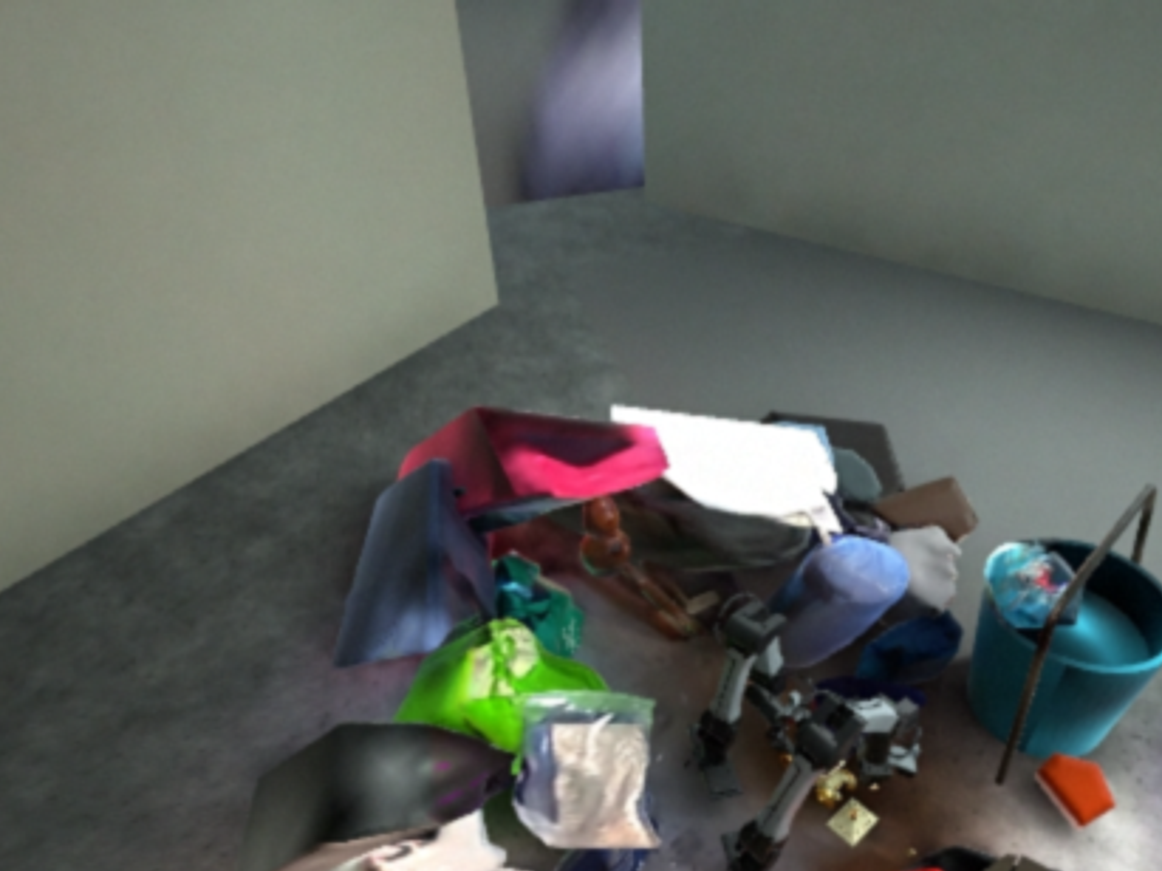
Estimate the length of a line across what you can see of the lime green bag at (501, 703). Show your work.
Actual size ≈ 27.9 cm
Edge pixels: (483, 740), (535, 636)
Size in the image = √((535 − 483)² + (740 − 636)²) = 116 px
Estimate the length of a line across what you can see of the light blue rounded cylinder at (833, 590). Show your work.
Actual size ≈ 25.9 cm
Edge pixels: (812, 548), (856, 636)
Size in the image = √((856 − 812)² + (636 − 548)²) = 98 px
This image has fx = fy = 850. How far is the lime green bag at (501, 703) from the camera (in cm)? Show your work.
Distance = focal length × actual size ÷ size in the image = 850 × 27.9 ÷ 116 = 204.4 cm
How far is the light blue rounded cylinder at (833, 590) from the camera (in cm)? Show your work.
Distance = focal length × actual size ÷ size in the image = 850 × 25.9 ÷ 98 = 224.6 cm
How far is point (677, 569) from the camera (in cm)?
244.9
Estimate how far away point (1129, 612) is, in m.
2.127
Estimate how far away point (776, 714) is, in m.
2.099
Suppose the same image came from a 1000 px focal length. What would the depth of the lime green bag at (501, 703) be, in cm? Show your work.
Distance = focal length × actual size ÷ size in the image = 1000 × 27.9 ÷ 116 = 240.5 cm
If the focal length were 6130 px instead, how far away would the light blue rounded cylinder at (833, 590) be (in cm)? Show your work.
Distance = focal length × actual size ÷ size in the image = 6130 × 25.9 ÷ 98 = 1620.1 cm
